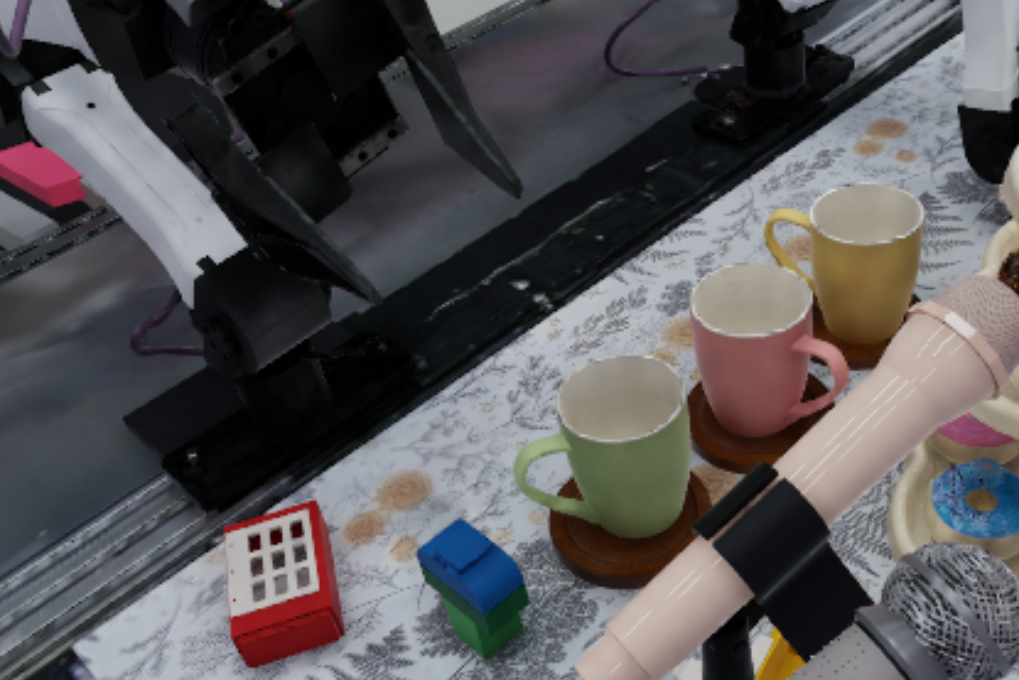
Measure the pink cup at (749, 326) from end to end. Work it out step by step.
Real size ~ 11.8 cm
Edges: (720, 267), (795, 419)
Size in pixels = sqrt((795 - 720)**2 + (419 - 267)**2) = 169 px
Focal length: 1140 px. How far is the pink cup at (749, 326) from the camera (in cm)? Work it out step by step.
Depth = focal length * real size / size in pixels = 1140 * 11.8 / 169 = 79.6 cm
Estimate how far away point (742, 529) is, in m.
0.444
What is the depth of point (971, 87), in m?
0.906
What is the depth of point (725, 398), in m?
0.786
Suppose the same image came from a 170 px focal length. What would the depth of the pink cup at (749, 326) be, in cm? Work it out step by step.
Depth = focal length * real size / size in pixels = 170 * 11.8 / 169 = 11.9 cm
